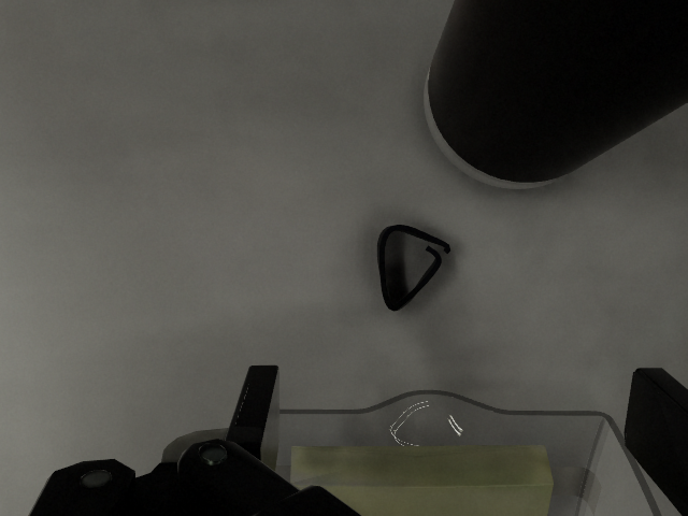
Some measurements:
To face the spot at (488,234) head-on, the hand should translate 0.03 m right and 0.02 m up.
The TCP must translate sideways to align with the spot at (281,2), by 0.05 m left.
Depth-wise, along the approach, the black clip at (432,269) lies in front of the fingers by 0.07 m.
The spot at (77,323) lies roughly 0.15 m from the fingertips.
For the jaws to point directly at the spot at (281,2), the camera frame direction is up.
The approach-axis offset between the TCP and the spot at (488,234) is 0.09 m.
The forward offset of the spot at (281,2) from the gripper's fingertips along the approach axis is 0.12 m.
